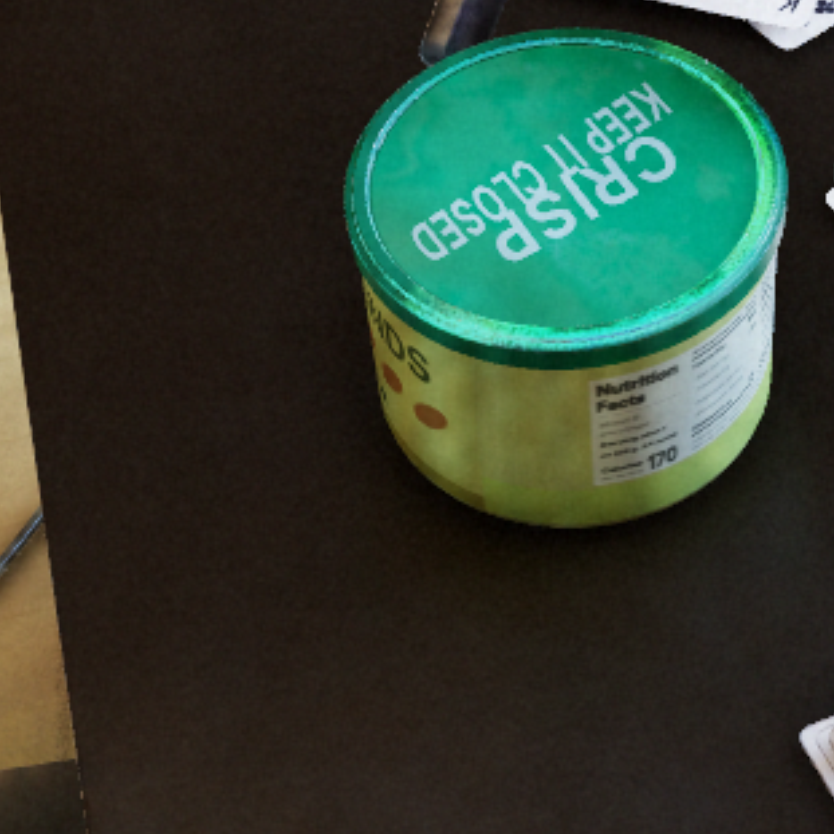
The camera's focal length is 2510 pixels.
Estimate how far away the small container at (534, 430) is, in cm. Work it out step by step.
Actual size: about 8.0 cm
Edge pixels: (383, 406), (769, 386)
Apparent size = sqrt((769 - 383)^2 + (406 - 386)^2) = 387 px
Distance from the camera = focal length * actual size / apparent size = 2510 * 8.0 / 387 = 51.9 cm
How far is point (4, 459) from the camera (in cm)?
150.0
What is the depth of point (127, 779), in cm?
49.8
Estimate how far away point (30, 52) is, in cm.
63.4
